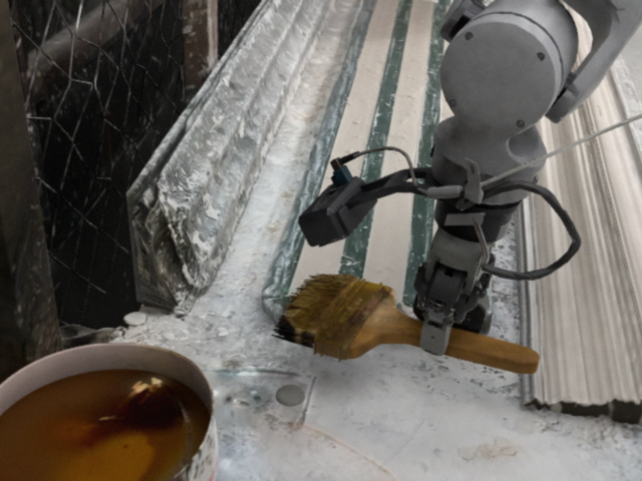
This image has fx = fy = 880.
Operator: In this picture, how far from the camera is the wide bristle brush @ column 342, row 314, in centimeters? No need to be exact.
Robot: Roughly 74 centimetres.
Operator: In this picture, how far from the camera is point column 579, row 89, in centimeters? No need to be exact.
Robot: Roughly 56 centimetres.
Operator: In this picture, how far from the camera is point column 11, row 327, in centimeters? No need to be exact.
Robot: Roughly 73 centimetres.
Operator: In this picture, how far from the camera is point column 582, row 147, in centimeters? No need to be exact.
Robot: Roughly 118 centimetres.
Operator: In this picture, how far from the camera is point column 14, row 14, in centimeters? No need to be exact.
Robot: Roughly 99 centimetres.
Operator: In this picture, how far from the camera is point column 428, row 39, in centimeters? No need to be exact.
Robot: Roughly 156 centimetres.
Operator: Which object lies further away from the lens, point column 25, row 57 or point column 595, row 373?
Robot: Point column 25, row 57 is the farther one.
